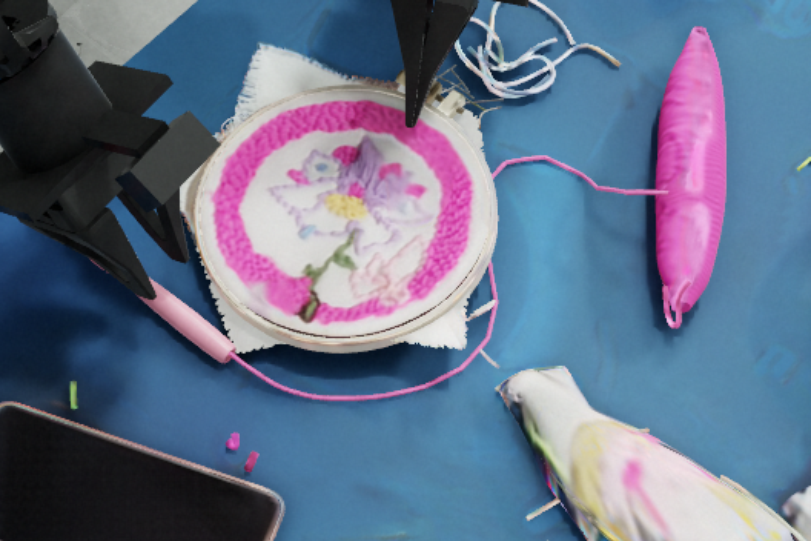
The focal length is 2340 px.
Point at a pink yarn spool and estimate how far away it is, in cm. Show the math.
Pixel: (699, 114)
Edge pixels: (656, 176), (726, 176)
Size in pixels = 726 − 656 = 70 px
Physical size ≈ 3.7 cm
Distance = focal length × physical size / size in pixels = 2340 × 3.7 / 70 = 123.7 cm
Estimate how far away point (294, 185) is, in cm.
126.3
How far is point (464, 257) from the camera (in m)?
1.230
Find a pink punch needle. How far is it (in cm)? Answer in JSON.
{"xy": [206, 338], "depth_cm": 122.7}
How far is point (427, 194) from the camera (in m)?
1.254
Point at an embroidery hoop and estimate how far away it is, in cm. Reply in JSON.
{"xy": [315, 171], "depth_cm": 126.8}
